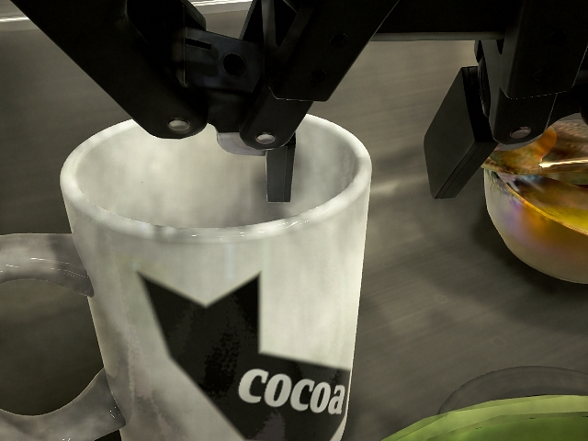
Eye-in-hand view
Along the viewing direction, how far away is pixel (239, 186) in cm? Digits only.
=> 20.8
Which has the lower depth value, pixel (518, 346) or pixel (244, 51)?
=> pixel (244, 51)
Give the depth of pixel (68, 92) relative to the camera. Give it in cm. Digits only.
=> 21.6
Compared with pixel (310, 148), is pixel (287, 257) closer to the camera? Yes or no?
=> yes
Let me know the depth of pixel (454, 116). Give it in cm. Digits only.
=> 14.5
